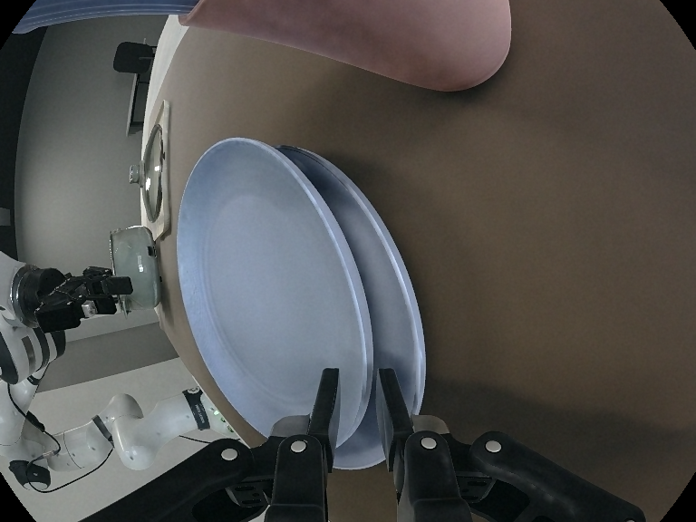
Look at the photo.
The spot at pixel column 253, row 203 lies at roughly 172 millimeters from the camera.
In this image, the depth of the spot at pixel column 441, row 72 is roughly 73 millimeters.
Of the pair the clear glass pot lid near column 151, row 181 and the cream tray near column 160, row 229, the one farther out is the cream tray.
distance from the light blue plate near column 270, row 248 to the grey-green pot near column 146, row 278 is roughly 632 millimeters
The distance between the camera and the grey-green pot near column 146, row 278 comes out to 589 millimeters.
